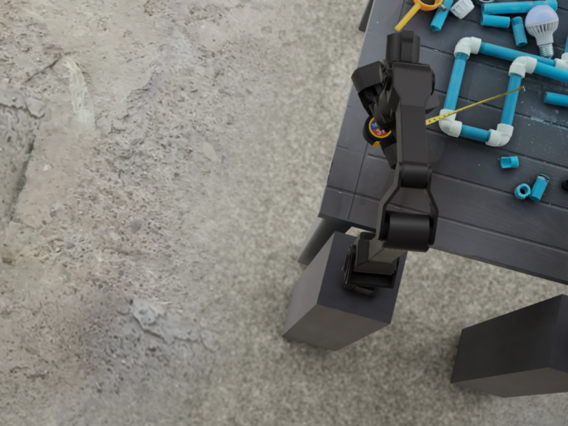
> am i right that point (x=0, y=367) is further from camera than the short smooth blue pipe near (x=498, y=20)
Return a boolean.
True
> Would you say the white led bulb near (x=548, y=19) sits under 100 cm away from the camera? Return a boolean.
False
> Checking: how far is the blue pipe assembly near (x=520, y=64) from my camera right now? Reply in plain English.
In this image, the depth of the blue pipe assembly near (x=520, y=64) is roughly 196 cm.
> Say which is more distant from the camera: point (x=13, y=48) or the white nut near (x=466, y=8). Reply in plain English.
Seen from the camera, of point (x=13, y=48) and the white nut near (x=466, y=8) the further one is point (x=13, y=48).
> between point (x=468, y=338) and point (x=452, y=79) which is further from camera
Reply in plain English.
Of point (x=468, y=338) and point (x=452, y=79), the one with the larger depth is point (x=468, y=338).
